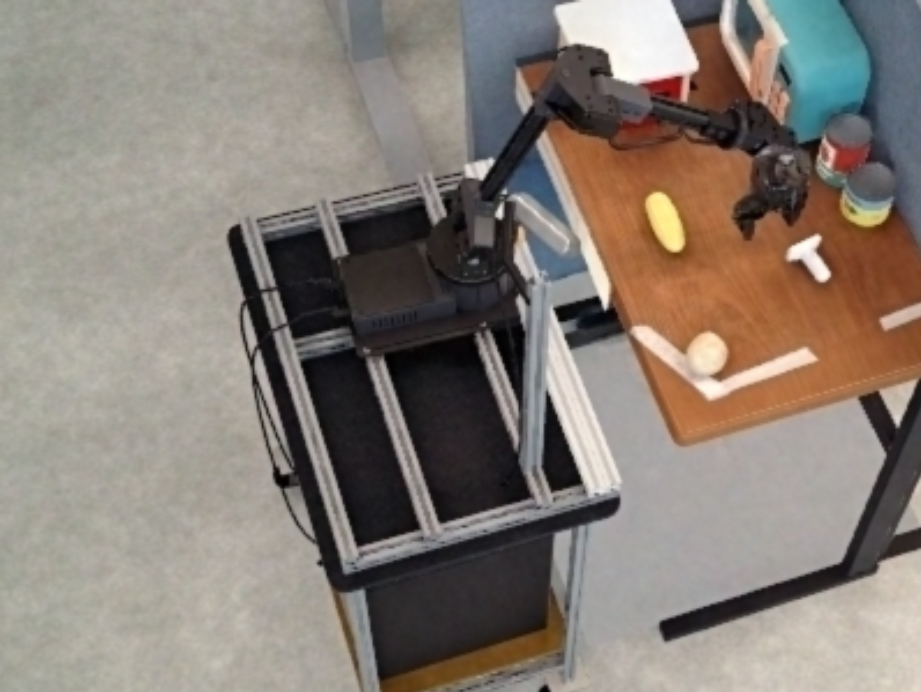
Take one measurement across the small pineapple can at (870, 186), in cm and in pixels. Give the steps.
Real size ≈ 8.2 cm
Opposite edges: (858, 223), (878, 162)
Size in pixels = √((878 − 858)² + (223 − 162)²) = 64 px
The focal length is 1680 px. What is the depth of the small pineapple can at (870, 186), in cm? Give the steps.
Depth = focal length × real size / size in pixels = 1680 × 8.2 / 64 = 215.2 cm
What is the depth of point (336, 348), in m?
2.006
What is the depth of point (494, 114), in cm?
230.0
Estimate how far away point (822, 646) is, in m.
2.563
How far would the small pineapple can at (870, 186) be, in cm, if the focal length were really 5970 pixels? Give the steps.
Depth = focal length × real size / size in pixels = 5970 × 8.2 / 64 = 764.9 cm
